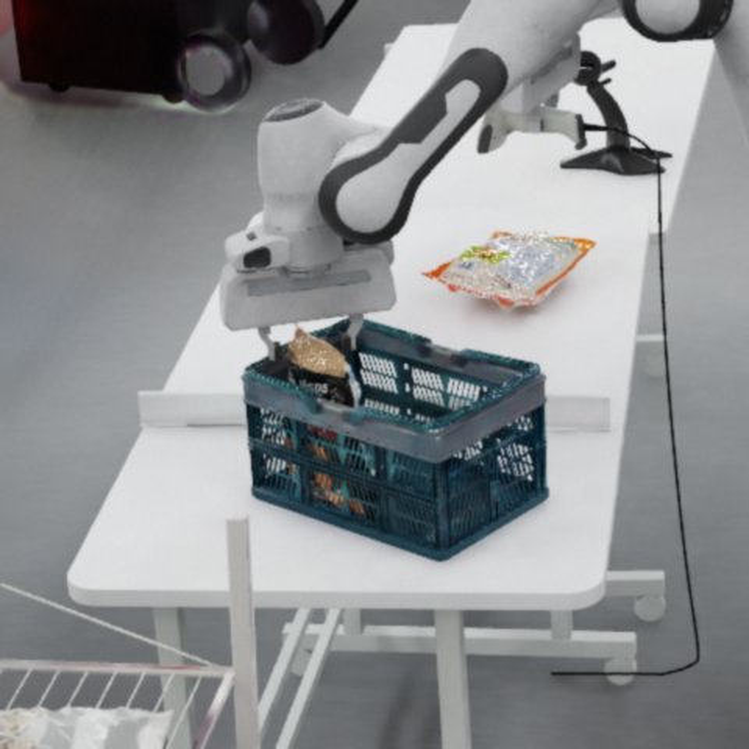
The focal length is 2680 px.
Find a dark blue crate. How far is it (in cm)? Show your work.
Position in the image: (422, 501)
Edge pixels: (243, 399), (545, 477)
Size in pixels = sqrt((545 - 243)**2 + (477 - 399)**2) = 312 px
Physical size ~ 36.1 cm
Distance from the camera = focal length * physical size / size in pixels = 2680 * 36.1 / 312 = 310.1 cm
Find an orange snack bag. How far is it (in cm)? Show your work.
Position in the image: (518, 273)
Edge pixels: (430, 270), (570, 270)
Size in pixels = 570 - 430 = 140 px
Physical size ~ 19.5 cm
Distance from the camera = focal length * physical size / size in pixels = 2680 * 19.5 / 140 = 373.3 cm
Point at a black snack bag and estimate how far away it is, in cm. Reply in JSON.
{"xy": [328, 378], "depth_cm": 303.4}
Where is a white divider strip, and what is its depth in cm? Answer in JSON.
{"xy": [231, 409], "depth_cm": 334.2}
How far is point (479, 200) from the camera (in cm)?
419.2
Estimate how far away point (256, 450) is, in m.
3.13
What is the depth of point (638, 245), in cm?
385.8
